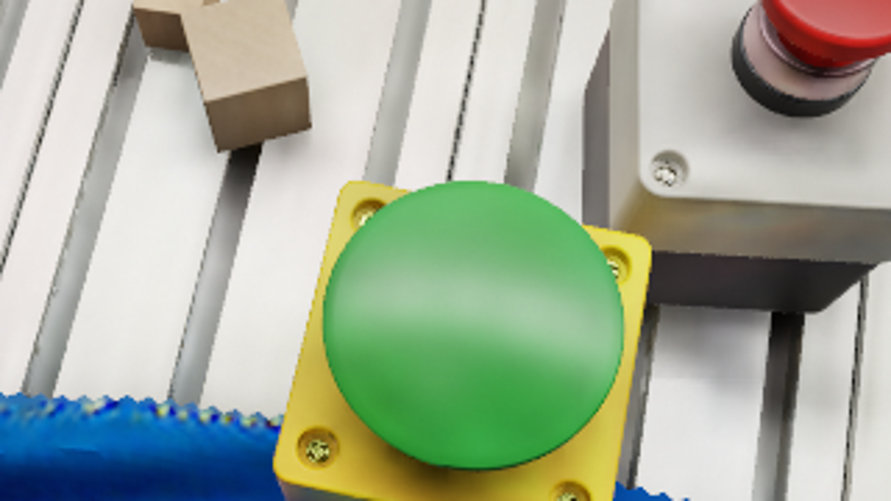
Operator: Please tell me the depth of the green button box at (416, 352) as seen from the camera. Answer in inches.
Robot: about 8.3 in
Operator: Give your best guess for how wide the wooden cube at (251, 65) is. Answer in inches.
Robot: about 1.1 in
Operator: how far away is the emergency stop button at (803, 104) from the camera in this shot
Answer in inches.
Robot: about 9.5 in
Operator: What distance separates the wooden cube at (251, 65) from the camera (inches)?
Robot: about 11.6 in
